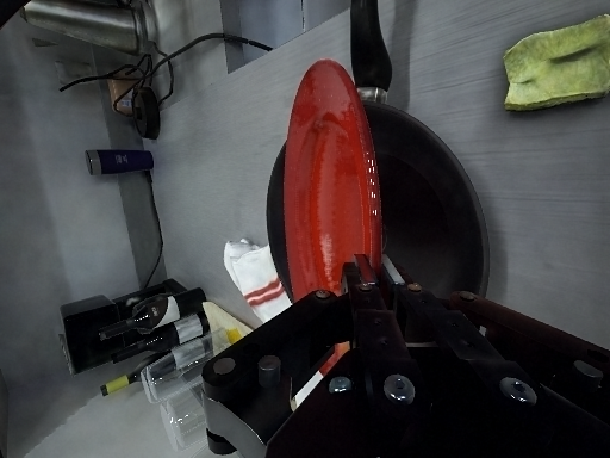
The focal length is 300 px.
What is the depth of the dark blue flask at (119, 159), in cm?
96.2
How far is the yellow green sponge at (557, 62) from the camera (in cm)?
21.4
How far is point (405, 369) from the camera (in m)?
0.07
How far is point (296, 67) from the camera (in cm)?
43.7
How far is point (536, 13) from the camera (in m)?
0.23
